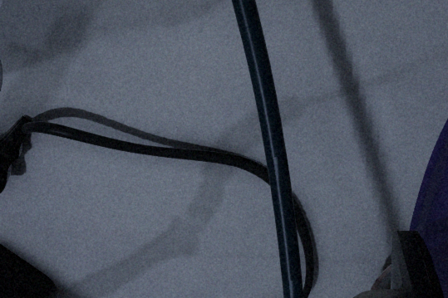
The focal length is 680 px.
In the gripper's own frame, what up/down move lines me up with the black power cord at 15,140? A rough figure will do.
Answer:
1 inch down
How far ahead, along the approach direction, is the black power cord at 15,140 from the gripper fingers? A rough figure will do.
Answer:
8 inches
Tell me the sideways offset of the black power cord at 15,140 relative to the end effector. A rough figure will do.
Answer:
8 inches to the left
